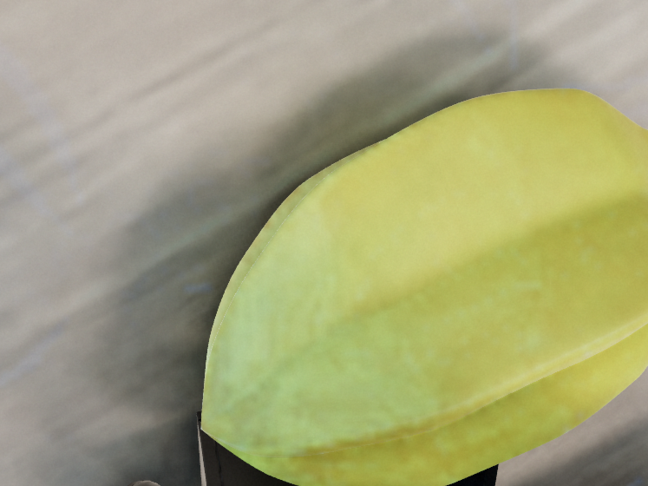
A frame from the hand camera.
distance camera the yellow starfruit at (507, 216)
8.6 cm.
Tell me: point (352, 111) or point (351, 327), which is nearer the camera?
Point (351, 327).
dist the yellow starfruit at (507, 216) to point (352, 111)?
4.4 cm.
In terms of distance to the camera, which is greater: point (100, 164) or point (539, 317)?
Point (100, 164).
